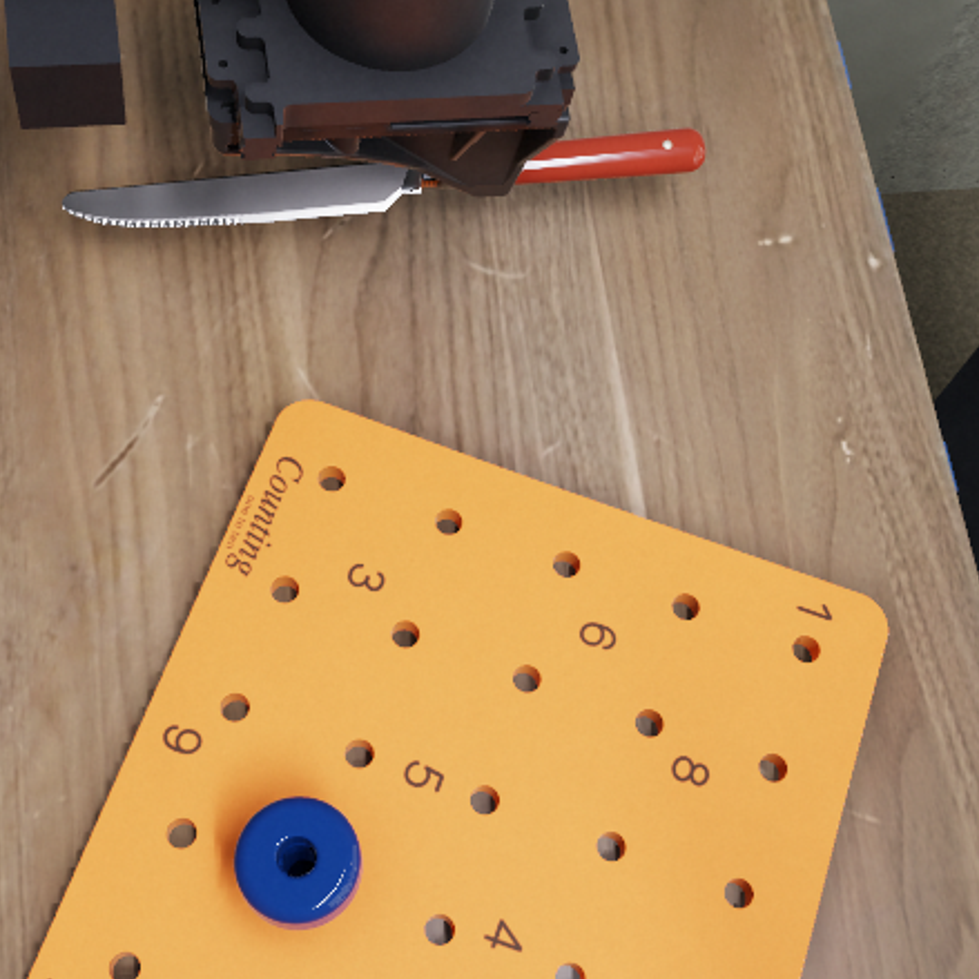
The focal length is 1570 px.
(1) I need the width of the blue peg toy.
Solution: 34 millimetres
(2) Work out how far the knife at (306, 192) is from the camera's viewpoint.
Solution: 511 millimetres
